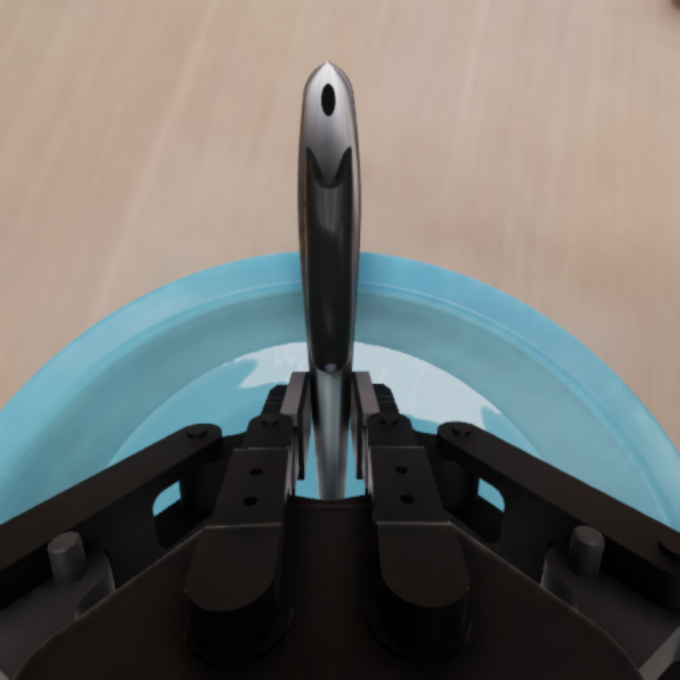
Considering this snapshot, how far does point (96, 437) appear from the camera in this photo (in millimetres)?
168

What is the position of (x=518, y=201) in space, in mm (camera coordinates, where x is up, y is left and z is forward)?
(87, -112, 270)

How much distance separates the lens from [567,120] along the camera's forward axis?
284 millimetres

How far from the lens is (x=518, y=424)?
186mm

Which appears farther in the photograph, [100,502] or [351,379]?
[351,379]

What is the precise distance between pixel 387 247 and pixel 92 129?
204mm

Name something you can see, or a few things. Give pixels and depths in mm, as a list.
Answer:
- ladle [318,242]: 130 mm

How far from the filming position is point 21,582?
71mm

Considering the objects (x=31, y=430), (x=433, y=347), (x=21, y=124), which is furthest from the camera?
(x=21, y=124)

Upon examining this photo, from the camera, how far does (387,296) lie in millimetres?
159

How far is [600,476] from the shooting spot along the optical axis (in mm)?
161

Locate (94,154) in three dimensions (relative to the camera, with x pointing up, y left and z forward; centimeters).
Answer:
(11.7, 15.5, 27.1)

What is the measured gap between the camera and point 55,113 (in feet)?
0.907

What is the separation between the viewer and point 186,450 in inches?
4.01

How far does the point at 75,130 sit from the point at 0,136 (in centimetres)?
4.6

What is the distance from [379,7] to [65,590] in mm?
367

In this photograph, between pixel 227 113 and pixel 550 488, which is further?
pixel 227 113

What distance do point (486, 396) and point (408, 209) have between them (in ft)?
0.438
